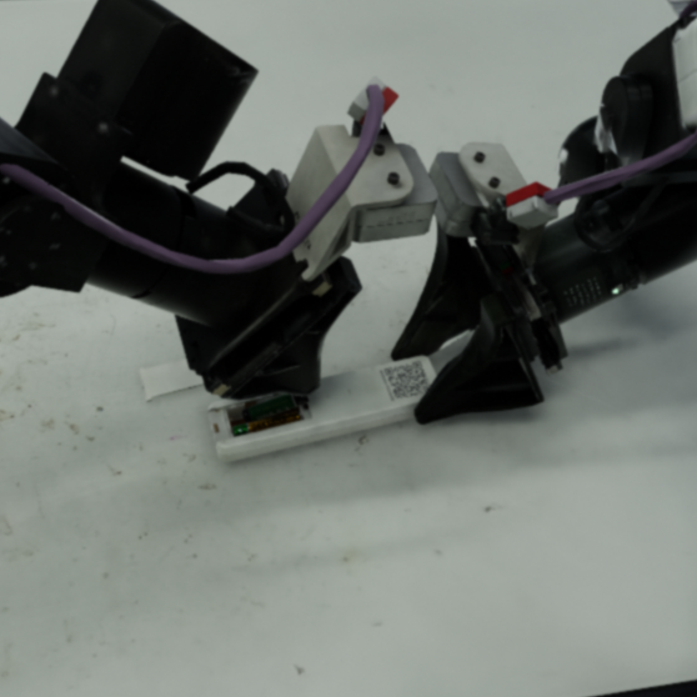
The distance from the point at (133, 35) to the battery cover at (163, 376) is 290 millimeters.
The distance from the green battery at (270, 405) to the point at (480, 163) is 200 millimeters.
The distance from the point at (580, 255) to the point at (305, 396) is 186 millimeters.
